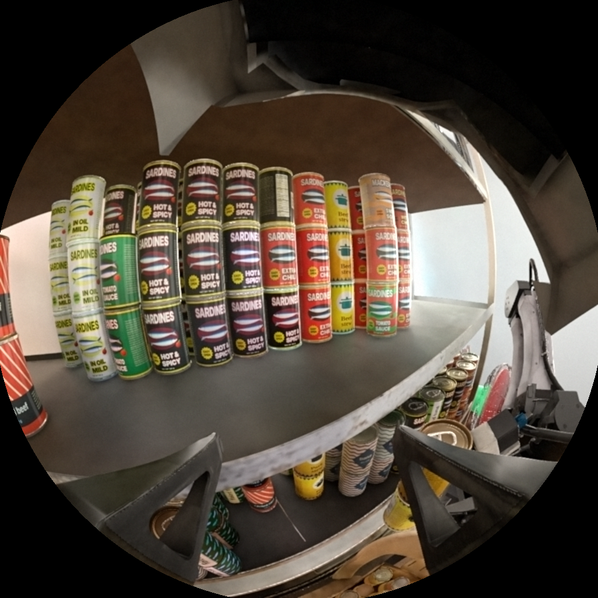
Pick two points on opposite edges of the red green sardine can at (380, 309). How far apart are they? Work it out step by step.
True size ≈ 5.0 cm
Edges: (366, 309), (397, 310)
Apparent size = √((397 - 366)² + (310 - 309)²) = 31 px
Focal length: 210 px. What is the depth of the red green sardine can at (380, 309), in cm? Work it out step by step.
Depth = focal length × true size / apparent size = 210 × 5.0 / 31 = 33.9 cm
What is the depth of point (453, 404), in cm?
34.2
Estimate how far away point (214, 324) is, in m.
0.236
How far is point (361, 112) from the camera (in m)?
0.157
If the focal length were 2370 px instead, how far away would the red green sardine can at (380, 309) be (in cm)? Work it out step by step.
Depth = focal length × true size / apparent size = 2370 × 5.0 / 31 = 382.3 cm
